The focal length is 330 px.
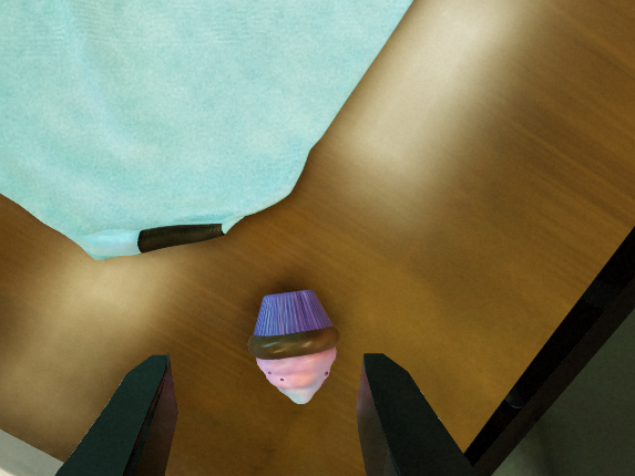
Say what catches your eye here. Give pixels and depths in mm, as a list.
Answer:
- light blue cloth (146, 1): 148 mm

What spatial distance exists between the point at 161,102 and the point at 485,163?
0.194 meters

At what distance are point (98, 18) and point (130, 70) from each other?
31mm

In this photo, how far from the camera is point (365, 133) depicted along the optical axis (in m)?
0.190

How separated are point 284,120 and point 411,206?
0.093 m

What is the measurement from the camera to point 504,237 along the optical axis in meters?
0.222

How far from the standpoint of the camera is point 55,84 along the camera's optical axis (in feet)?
0.503

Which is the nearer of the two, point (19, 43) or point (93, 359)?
point (19, 43)

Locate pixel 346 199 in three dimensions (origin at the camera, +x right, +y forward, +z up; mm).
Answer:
(15, 201, 26)

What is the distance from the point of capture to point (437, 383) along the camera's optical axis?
0.805 feet

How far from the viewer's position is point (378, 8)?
0.168 meters

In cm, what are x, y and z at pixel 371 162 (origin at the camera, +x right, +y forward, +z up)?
(3.0, 19.6, 4.8)

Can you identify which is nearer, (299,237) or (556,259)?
(299,237)

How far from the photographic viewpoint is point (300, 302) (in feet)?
0.599

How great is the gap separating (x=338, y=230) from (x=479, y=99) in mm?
112

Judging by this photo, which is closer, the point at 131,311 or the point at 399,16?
the point at 399,16

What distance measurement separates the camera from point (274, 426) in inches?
9.39

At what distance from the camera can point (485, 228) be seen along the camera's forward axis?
21.9 cm
